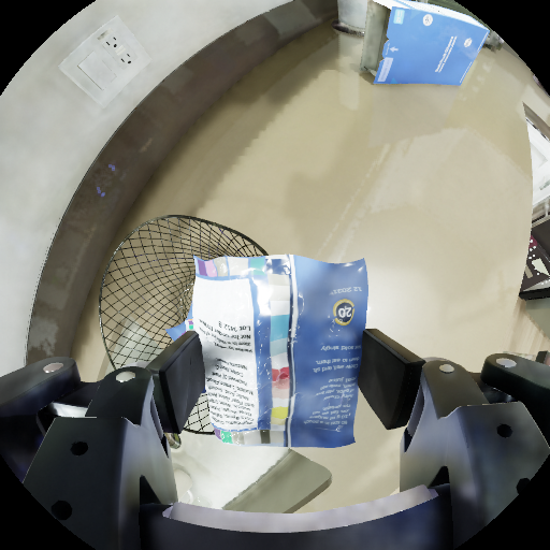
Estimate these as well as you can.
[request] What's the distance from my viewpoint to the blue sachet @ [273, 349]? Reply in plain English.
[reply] The blue sachet @ [273, 349] sits about 7.3 centimetres away.
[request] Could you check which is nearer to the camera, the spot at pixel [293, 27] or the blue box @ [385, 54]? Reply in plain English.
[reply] The blue box @ [385, 54].
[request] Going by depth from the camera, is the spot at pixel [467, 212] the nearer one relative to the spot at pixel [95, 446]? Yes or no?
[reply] No.
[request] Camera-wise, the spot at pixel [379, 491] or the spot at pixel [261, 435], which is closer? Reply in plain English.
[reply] The spot at pixel [261, 435], by the look of it.
